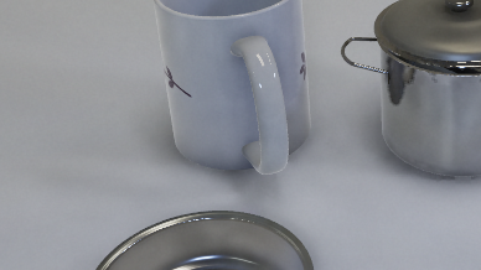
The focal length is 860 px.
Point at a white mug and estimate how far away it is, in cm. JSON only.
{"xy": [212, 103], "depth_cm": 46.6}
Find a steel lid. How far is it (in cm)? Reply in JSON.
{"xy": [410, 29], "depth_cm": 46.7}
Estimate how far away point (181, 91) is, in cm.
47.2
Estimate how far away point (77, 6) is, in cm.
68.5
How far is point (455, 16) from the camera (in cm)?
47.2
